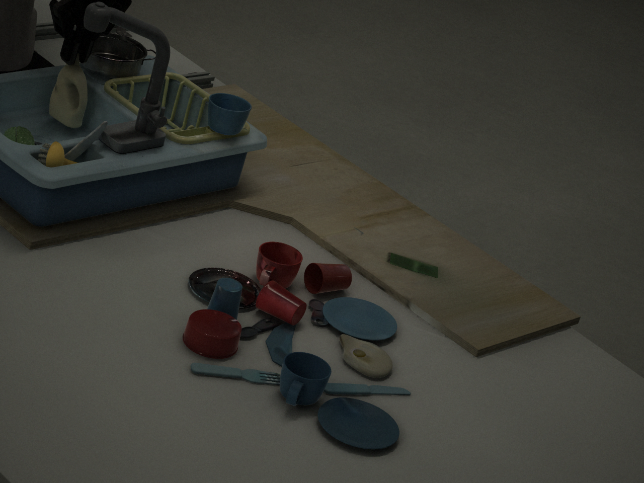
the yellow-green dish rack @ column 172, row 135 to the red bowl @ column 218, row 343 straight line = 38 cm.
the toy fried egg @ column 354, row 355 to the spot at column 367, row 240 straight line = 31 cm.
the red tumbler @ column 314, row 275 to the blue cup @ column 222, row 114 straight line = 26 cm.
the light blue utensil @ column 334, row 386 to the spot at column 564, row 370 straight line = 35 cm.
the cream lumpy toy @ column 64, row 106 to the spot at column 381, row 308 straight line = 53 cm.
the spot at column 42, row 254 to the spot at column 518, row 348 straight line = 63 cm.
